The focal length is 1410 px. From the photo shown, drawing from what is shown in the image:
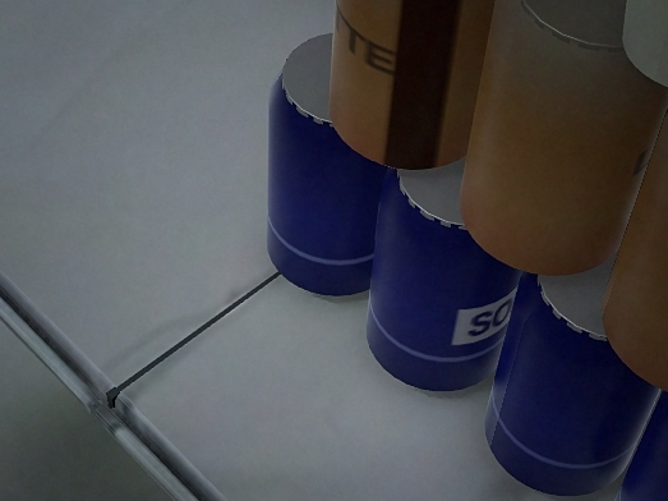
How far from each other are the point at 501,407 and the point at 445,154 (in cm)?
11.2

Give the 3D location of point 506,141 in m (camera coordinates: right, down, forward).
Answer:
(0.058, -0.037, 0.474)

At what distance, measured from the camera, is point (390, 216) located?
55.6 cm

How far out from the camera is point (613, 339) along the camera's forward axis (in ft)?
1.621

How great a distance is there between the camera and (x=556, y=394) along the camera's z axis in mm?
538

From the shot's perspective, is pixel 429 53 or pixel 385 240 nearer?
pixel 429 53

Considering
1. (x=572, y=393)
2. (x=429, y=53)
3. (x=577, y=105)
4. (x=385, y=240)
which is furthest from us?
(x=385, y=240)

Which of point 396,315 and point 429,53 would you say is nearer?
point 429,53

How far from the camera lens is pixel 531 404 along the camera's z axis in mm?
553

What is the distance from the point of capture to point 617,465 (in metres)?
0.585

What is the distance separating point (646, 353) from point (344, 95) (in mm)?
149

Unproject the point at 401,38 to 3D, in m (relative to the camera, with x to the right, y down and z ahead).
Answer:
(0.024, -0.074, 0.491)

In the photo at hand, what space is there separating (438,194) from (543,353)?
0.242ft

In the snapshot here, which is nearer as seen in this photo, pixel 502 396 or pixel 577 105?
pixel 577 105

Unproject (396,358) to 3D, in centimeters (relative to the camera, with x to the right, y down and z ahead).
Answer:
(2.7, 4.7, 61.4)

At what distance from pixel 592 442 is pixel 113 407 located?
0.213m

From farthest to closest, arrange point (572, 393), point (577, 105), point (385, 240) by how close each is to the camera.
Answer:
point (385, 240) → point (572, 393) → point (577, 105)

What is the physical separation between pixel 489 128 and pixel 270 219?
18.3 cm

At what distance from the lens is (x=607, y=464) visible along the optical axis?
22.73 inches

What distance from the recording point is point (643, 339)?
477 mm

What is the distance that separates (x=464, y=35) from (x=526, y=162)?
0.171 ft

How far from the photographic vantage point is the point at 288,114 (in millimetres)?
578

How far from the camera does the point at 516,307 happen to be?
21.25 inches
